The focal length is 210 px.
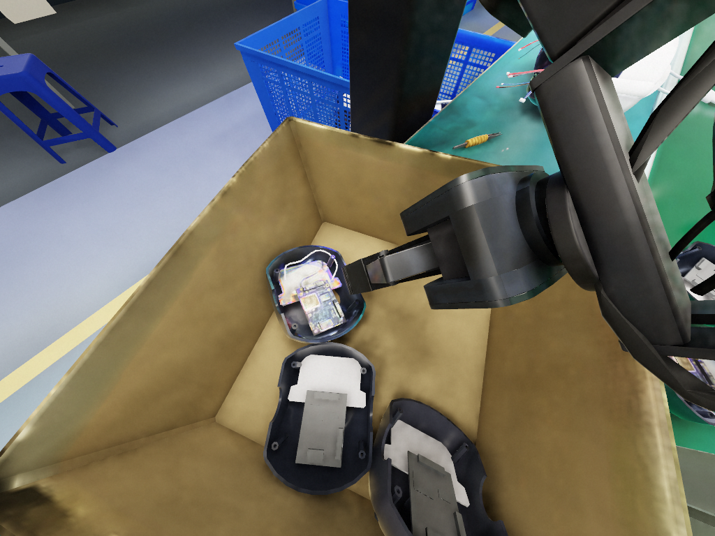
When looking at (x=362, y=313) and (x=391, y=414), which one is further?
(x=362, y=313)

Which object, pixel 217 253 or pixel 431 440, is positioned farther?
pixel 431 440

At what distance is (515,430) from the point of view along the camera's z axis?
17.3 centimetres

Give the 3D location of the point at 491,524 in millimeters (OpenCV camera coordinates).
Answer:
(95, 182, 152)

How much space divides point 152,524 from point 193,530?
18mm

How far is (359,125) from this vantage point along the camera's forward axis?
588 millimetres

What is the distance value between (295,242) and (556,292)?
0.887 ft

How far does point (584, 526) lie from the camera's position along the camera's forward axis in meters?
0.111

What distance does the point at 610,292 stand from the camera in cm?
7.1

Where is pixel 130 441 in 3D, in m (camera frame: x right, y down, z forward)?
(-0.150, 0.114, 0.141)

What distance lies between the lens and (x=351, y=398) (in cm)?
21.0

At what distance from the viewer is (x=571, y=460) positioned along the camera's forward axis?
0.418ft

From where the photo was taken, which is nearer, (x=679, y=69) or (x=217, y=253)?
(x=217, y=253)

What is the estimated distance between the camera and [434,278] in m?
0.292

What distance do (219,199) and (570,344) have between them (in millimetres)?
278

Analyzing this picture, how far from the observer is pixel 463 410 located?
0.226 meters

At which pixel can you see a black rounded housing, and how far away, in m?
(322, 416), 0.196 m

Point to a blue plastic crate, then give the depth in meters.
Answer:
(253, 61), 0.917 meters

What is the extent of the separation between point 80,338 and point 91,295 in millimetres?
221
